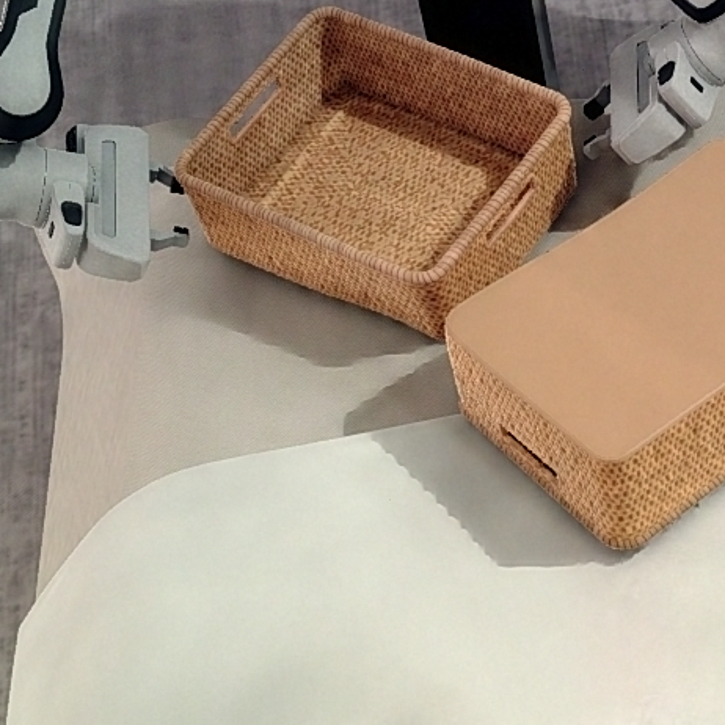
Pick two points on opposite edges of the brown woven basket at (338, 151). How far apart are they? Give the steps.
Physical span ≈ 38.6 cm
Opposite edges: (224, 106), (544, 234)
Span in pixels = sqrt((544 - 224)^2 + (234 - 106)^2) = 345 px
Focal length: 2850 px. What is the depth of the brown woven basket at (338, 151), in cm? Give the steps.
Distance from the camera = focal length * physical span / span in pixels = 2850 * 38.6 / 345 = 318.9 cm
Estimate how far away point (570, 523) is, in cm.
287.9
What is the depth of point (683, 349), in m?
2.82
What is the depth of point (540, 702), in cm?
277.4
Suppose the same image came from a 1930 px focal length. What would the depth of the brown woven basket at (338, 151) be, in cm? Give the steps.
Distance from the camera = focal length * physical span / span in pixels = 1930 * 38.6 / 345 = 215.9 cm
